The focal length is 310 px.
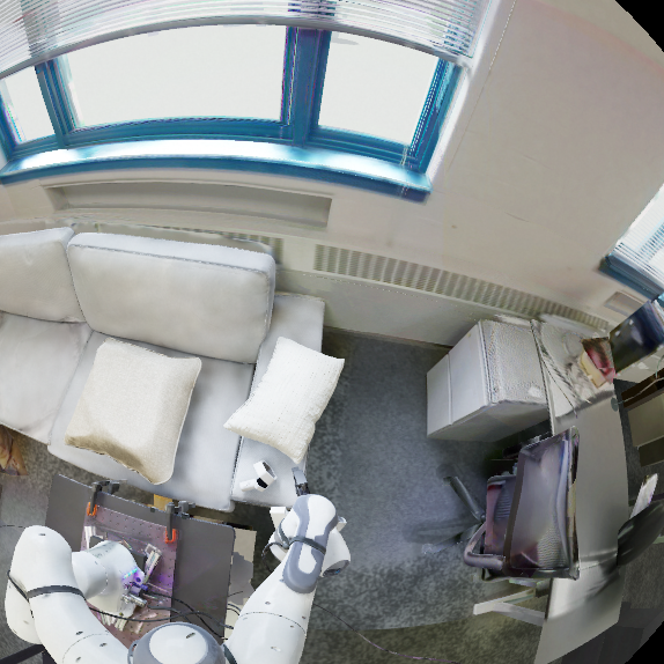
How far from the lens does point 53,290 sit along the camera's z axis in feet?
3.421

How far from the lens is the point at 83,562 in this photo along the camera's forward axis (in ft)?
1.195

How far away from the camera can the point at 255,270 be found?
1.055m

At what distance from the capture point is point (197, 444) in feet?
3.481

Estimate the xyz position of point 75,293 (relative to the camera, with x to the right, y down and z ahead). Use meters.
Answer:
(-1.147, -0.182, 1.074)

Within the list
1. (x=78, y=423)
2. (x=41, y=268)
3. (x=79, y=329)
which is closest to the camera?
(x=78, y=423)

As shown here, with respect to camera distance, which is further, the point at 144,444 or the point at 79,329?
the point at 79,329

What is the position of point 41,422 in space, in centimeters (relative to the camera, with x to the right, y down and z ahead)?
(-129.2, 40.8, 92.9)

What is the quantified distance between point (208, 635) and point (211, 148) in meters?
1.289

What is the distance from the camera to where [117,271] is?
0.996 meters

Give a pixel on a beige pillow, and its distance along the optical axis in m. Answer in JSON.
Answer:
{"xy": [142, 386], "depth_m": 0.967}

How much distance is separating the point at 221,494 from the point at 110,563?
0.577m

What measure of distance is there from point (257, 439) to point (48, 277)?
1.204m

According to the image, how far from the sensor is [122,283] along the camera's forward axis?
3.356 feet

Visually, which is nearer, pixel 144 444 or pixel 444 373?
pixel 144 444

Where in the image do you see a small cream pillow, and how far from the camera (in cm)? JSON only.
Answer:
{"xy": [281, 426], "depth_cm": 97.2}

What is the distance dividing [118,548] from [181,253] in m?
0.971

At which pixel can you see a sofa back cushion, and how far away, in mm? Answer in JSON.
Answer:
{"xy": [228, 303], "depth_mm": 1092}

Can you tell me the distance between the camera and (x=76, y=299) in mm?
1114

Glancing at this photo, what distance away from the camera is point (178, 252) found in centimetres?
101.9
